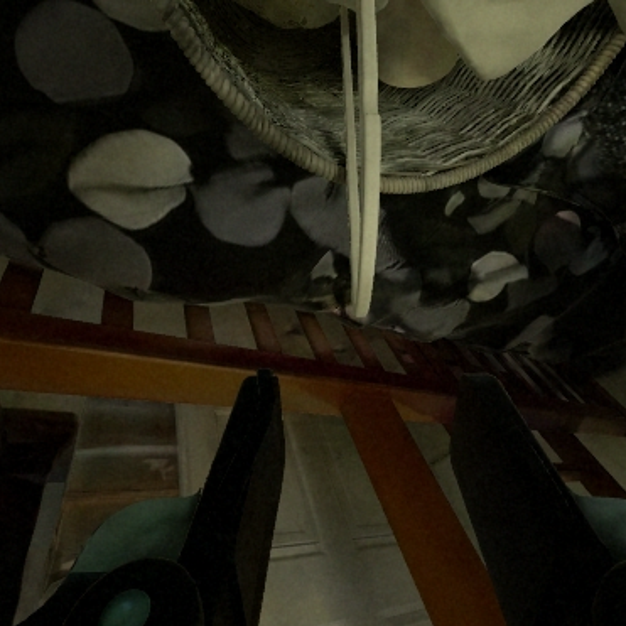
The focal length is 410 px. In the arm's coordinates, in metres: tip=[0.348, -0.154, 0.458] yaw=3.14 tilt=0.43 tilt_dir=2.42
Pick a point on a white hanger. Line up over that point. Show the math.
White hanger: pixel (368, 91)
Where the gripper would land: (195, 54)
Gap right in the image: about 0.032 m
Gap up in the image: about 0.038 m (measured parallel to the ground, though from here the point appears below the landing spot)
Image right, in the arm's axes = (cos(yaw), sin(yaw)) = (cos(3.14), sin(3.14)) = (-1.000, 0.002)
Image up, in the arm's axes = (-sin(yaw), cos(yaw)) = (-0.002, -1.000)
Move = gap right * image right + gap up * image up = 0.032 * (-1.000, 0.002) + 0.038 * (-0.002, -1.000) = (-0.032, -0.038) m
New position = tip + move = (0.348, -0.154) + (-0.032, -0.038) = (0.316, -0.192) m
Length of the move = sqrt((-0.032)^2 + (-0.038)^2) = 0.050 m
Already lined up (within 0.02 m)? 0.050 >= 0.02, so no
